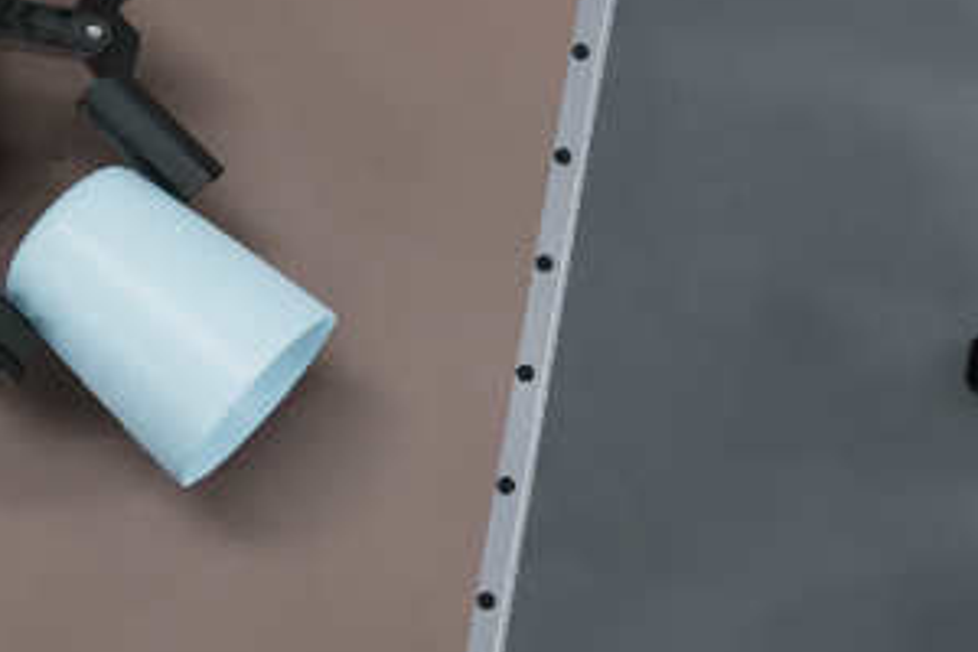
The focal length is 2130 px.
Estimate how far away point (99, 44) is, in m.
0.65
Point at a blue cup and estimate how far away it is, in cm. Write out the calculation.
Location: (148, 350)
Opposite edges: (86, 384), (230, 240)
Size in the image = sqrt((230 - 86)**2 + (384 - 240)**2) = 204 px
True size ~ 6.2 cm
Distance from the camera = focal length * true size / size in the image = 2130 * 6.2 / 204 = 64.7 cm
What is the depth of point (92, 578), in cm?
69.0
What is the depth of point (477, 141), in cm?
73.9
